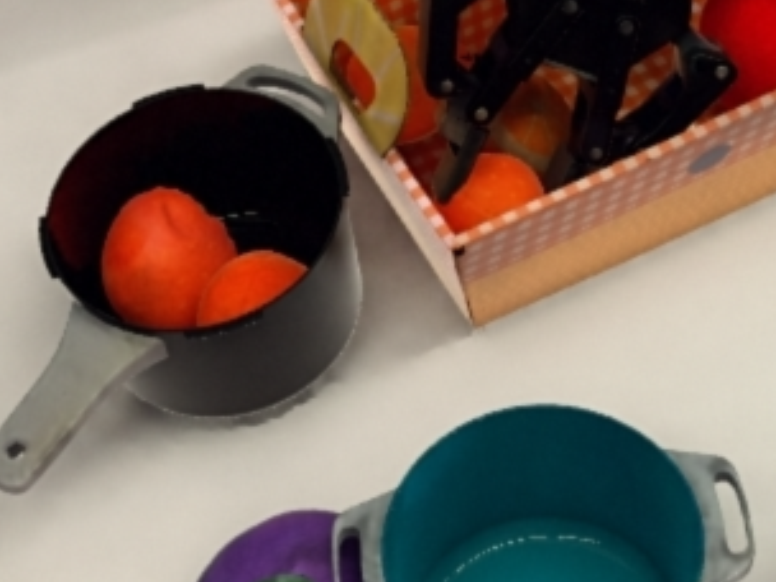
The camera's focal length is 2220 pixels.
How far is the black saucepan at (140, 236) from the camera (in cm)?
87.4
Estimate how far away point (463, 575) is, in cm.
85.2
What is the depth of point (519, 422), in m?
0.81
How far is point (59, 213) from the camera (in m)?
0.86
